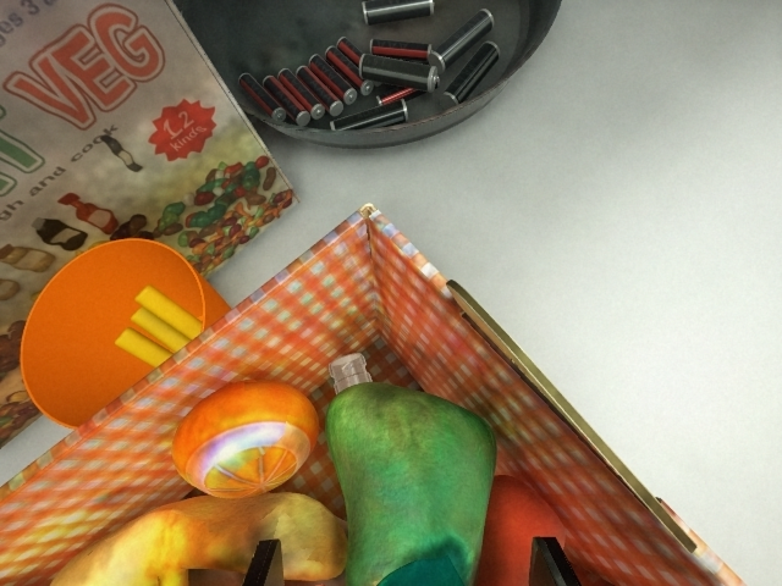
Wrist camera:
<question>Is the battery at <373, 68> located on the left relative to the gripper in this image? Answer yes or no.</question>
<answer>Yes.</answer>
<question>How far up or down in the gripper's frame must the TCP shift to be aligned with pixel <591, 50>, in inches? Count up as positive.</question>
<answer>8</answer>
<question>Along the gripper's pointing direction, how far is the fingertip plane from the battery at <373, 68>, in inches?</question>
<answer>7</answer>
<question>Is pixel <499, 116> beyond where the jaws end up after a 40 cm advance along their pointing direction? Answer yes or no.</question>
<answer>No.</answer>
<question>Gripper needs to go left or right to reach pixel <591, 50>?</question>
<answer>right</answer>
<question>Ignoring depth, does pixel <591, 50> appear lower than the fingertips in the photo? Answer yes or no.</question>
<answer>No.</answer>
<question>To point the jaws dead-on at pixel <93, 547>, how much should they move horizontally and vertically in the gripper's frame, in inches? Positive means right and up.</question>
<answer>[-5, -1]</answer>
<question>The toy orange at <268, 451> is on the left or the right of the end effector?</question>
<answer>left</answer>
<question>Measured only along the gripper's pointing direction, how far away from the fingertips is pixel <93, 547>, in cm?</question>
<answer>2</answer>
